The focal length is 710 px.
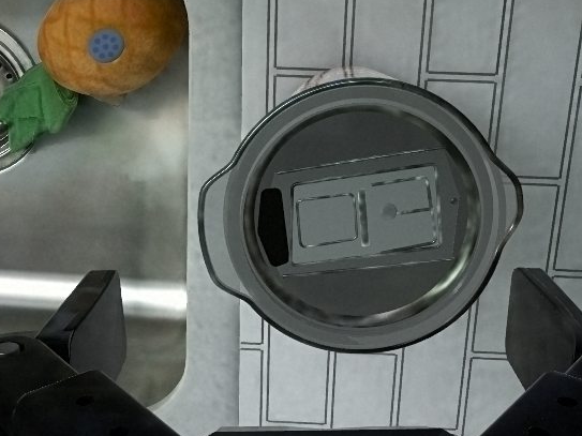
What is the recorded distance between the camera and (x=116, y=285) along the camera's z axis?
0.154m

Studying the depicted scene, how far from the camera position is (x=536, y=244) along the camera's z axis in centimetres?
36.8

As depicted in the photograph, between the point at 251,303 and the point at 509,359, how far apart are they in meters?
0.094

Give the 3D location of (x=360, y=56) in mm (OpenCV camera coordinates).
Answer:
(34, -78, 344)

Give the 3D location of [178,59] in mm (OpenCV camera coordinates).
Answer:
(-79, -111, 501)

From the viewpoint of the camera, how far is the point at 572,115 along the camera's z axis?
34.8 cm

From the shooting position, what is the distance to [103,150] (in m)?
0.526

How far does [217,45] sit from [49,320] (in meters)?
0.246

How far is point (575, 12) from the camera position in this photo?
0.334m

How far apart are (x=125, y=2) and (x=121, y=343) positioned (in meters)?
0.315

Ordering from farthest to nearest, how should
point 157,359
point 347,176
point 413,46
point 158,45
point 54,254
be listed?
point 54,254 → point 157,359 → point 158,45 → point 413,46 → point 347,176

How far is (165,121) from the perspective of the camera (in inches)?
20.31

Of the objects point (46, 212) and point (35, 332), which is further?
point (46, 212)

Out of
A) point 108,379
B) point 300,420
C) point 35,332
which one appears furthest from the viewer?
point 300,420

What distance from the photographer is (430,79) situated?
13.62 inches

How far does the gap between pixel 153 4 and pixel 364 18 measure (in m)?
0.150

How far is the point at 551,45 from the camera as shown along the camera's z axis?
0.339 m

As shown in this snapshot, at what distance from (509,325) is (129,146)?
0.410m

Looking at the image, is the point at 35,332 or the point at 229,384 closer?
the point at 35,332

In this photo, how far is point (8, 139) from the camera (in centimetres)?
54.0

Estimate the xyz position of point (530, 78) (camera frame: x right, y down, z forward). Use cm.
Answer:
(11.5, -6.7, 34.4)

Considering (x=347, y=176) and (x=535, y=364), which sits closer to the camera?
(x=535, y=364)

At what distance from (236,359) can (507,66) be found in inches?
8.35
